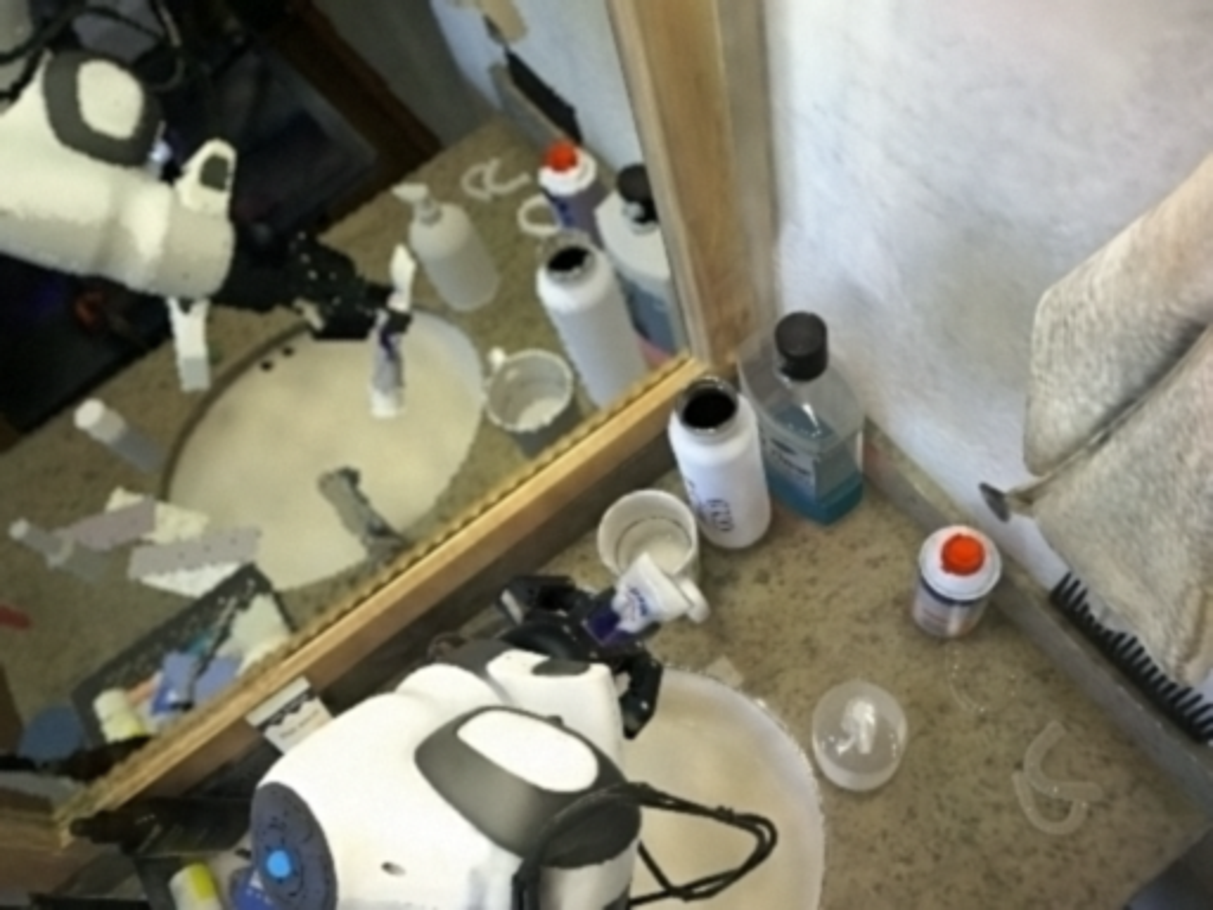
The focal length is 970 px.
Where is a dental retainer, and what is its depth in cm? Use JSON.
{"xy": [1076, 816], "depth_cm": 80.5}
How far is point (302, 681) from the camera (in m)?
0.875
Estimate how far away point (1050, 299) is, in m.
0.493
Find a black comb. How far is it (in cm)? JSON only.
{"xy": [1195, 731], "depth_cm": 73.6}
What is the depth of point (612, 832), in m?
0.434
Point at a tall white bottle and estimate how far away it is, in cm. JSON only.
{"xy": [728, 522], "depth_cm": 89.8}
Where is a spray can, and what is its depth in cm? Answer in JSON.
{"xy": [948, 593], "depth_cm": 79.3}
